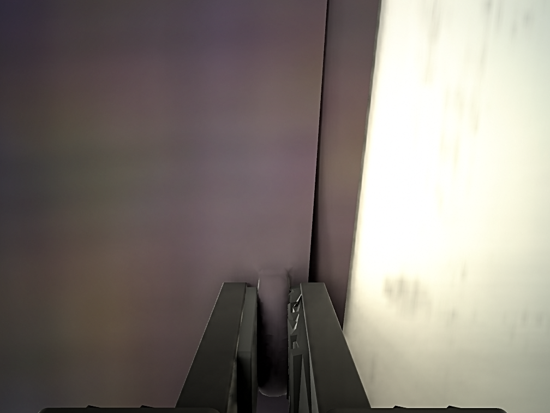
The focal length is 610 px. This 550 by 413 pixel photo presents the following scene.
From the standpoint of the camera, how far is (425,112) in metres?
0.179

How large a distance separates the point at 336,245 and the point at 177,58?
7.0 cm

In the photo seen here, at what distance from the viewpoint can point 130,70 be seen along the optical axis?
171 mm

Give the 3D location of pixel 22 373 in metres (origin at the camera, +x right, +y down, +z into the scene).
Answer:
(-0.076, 0.050, 0.185)

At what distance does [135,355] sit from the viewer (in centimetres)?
18.4

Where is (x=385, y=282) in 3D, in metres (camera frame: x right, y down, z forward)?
(0.034, 0.023, 0.187)

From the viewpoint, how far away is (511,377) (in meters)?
0.192

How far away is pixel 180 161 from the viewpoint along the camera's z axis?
0.174m

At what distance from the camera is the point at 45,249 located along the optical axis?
17.9cm

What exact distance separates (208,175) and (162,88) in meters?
0.027

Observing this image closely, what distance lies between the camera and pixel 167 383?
184 mm

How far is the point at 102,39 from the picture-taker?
0.555 feet

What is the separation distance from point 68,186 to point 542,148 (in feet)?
0.452

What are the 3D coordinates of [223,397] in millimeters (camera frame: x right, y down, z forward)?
(-9, 32, 102)

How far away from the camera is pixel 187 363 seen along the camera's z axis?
18.2 cm

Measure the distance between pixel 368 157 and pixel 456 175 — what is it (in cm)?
2.7

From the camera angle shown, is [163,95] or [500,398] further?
[500,398]

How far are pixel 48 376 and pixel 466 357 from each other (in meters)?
0.128

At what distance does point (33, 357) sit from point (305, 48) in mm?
121
